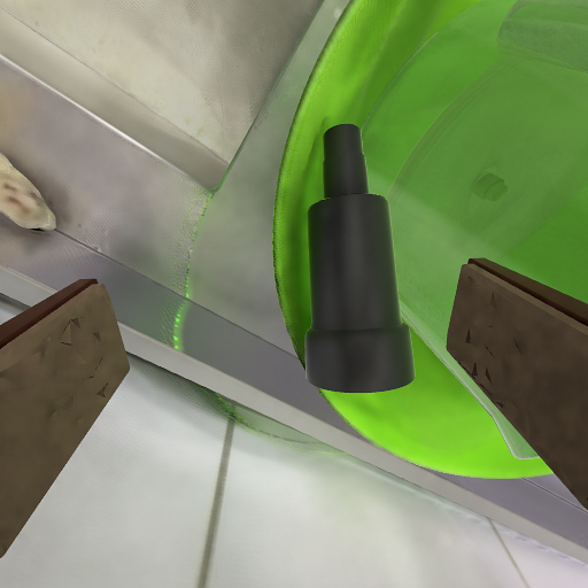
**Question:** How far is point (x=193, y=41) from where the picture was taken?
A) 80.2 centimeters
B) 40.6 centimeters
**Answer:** B

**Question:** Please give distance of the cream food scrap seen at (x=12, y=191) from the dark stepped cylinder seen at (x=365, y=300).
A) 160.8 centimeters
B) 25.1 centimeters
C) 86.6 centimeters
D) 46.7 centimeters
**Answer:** B

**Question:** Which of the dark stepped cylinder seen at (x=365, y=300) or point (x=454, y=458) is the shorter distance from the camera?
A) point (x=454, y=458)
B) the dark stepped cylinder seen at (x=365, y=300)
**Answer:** B

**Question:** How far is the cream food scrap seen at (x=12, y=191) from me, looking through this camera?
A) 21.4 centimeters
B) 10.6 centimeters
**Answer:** A

